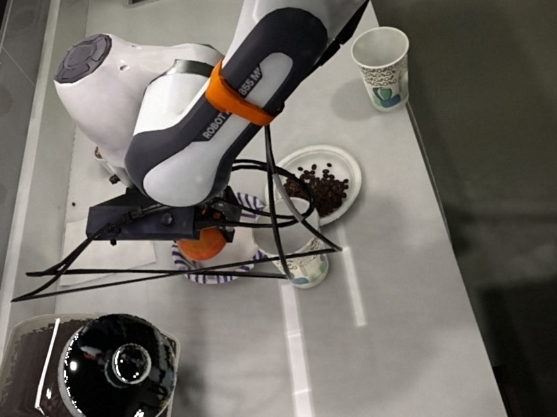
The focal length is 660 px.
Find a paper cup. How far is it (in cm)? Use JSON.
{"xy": [375, 52], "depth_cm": 106.3}
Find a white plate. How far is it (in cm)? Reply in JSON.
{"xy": [351, 168], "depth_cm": 100.8}
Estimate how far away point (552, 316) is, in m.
1.704
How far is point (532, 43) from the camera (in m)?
2.291
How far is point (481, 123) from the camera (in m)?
2.128
